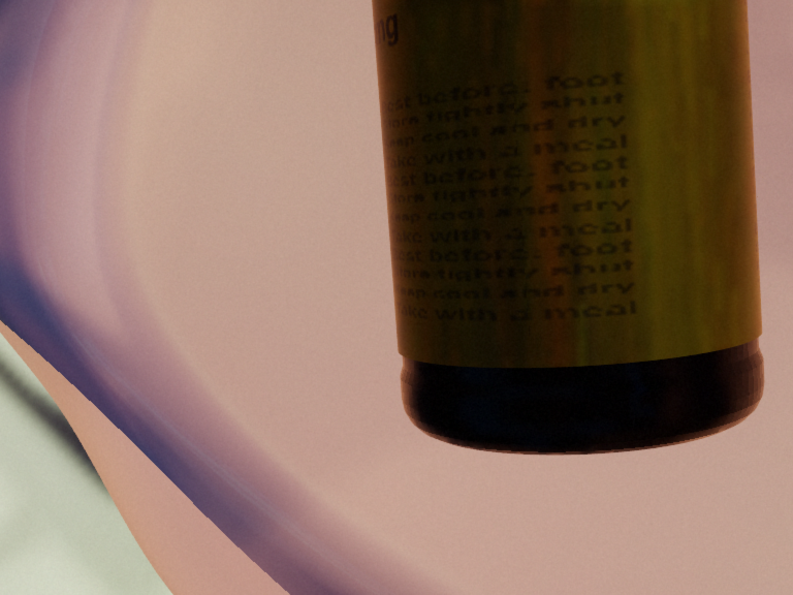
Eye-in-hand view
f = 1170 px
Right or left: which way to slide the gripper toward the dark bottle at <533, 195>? right
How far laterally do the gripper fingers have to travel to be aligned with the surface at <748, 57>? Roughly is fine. right by 5 centimetres
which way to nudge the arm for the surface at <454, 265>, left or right right
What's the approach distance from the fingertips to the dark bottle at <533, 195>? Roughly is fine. 4 centimetres
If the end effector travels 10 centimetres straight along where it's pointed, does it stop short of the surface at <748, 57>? no
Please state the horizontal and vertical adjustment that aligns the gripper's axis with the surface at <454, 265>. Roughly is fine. right by 2 centimetres, up by 1 centimetre
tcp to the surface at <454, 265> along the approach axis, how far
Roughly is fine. 5 centimetres
